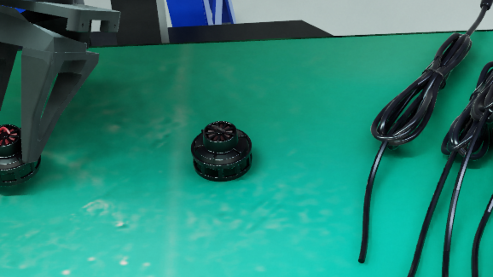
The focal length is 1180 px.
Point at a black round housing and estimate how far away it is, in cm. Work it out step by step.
Position in the image: (213, 141)
Opposite edges: (191, 151), (251, 151)
Size in pixels = 251 - 191 = 60 px
True size ~ 3.9 cm
Depth = focal length * true size / size in pixels = 1180 * 3.9 / 60 = 76.7 cm
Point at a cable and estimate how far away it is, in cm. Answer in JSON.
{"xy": [432, 88], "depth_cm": 78.8}
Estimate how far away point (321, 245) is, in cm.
70.1
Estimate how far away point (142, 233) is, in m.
0.716
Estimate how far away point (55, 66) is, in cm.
70.3
